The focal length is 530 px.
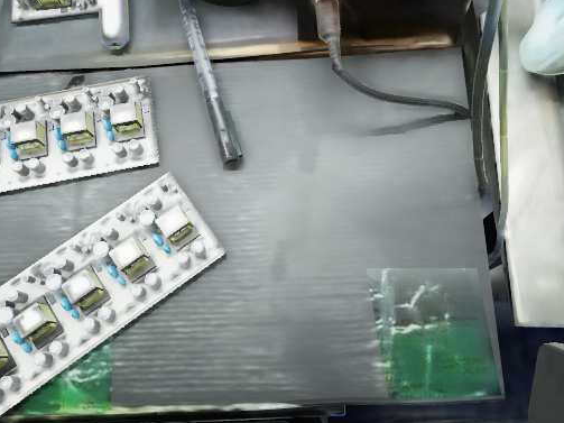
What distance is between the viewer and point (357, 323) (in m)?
0.326

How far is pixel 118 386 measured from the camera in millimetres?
322

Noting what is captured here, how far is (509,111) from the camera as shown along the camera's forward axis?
0.355 metres

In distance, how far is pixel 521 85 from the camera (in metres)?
0.359

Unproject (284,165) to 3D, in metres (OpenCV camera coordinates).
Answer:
(0.001, -0.031, 0.357)

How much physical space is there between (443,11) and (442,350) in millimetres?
218

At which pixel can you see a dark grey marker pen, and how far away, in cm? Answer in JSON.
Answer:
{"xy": [206, 89], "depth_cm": 36.2}

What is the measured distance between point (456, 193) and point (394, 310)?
8.7 cm

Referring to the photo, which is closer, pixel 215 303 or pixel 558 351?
pixel 558 351

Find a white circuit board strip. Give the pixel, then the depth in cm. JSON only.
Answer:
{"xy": [35, 139], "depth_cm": 34.8}

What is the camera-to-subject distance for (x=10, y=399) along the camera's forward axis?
317mm

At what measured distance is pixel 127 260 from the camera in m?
0.321

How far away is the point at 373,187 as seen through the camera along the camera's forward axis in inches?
13.76

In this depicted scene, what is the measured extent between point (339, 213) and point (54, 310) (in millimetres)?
190

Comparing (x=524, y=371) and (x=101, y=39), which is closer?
(x=101, y=39)

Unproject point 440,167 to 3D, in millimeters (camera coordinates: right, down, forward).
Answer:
(105, -29, 351)

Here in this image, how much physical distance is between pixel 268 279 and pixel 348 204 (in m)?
0.071

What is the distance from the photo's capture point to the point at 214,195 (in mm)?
353

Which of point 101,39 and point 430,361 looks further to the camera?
point 101,39
